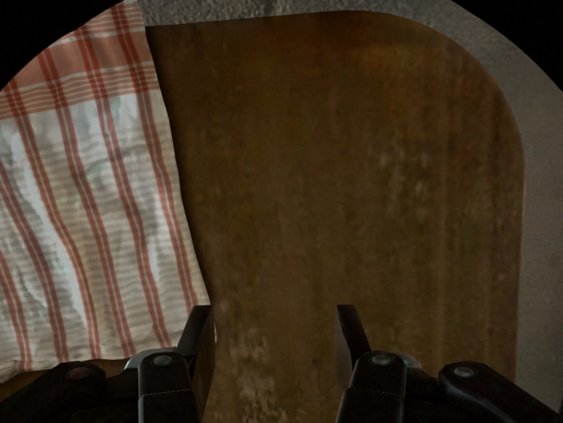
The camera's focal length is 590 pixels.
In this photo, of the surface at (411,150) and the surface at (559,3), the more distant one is the surface at (411,150).
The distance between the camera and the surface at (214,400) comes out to fifty centimetres.
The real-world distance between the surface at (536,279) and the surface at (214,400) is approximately one hundred nine centimetres.
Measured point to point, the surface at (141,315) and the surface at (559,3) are forty-seven centimetres apart.
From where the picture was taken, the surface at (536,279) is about one hundred thirty-eight centimetres away.
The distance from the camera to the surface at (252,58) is forty-one centimetres.
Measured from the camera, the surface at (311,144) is forty-three centimetres away.
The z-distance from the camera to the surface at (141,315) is forty-six centimetres.
